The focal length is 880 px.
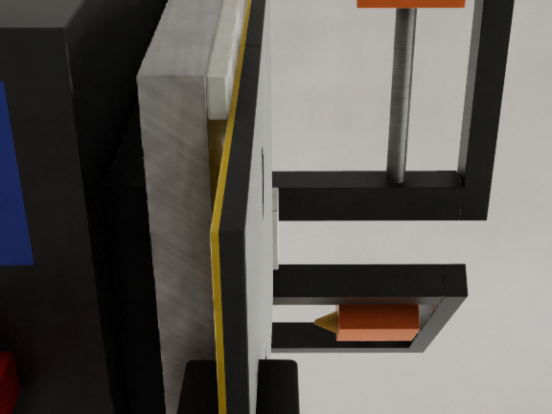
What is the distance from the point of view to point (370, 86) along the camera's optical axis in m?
0.52

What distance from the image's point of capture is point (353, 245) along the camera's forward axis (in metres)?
0.63

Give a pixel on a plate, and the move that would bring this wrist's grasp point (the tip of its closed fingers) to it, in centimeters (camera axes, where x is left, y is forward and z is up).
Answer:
[232, 287], offset (0.0, -4.6, 2.2)

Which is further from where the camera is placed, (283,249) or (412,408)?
(412,408)

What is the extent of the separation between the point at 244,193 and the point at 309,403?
2.416 ft

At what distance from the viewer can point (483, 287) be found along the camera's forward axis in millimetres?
674

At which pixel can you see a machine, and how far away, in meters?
(402,312), 0.372 meters

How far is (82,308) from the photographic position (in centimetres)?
14.9

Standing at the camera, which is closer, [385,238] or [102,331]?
[102,331]

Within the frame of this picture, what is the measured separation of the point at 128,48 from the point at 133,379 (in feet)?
0.21

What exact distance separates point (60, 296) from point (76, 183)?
0.072 ft

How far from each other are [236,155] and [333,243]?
1.704ft

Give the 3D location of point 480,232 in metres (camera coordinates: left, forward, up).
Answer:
(-0.145, 0.622, -0.018)

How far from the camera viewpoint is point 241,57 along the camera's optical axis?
5.92 inches

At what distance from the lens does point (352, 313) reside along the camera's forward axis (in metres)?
0.37

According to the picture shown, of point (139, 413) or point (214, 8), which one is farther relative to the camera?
point (139, 413)

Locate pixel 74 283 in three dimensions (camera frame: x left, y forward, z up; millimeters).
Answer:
(34, 147, -13)

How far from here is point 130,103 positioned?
179mm

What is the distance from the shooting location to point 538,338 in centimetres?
73.0
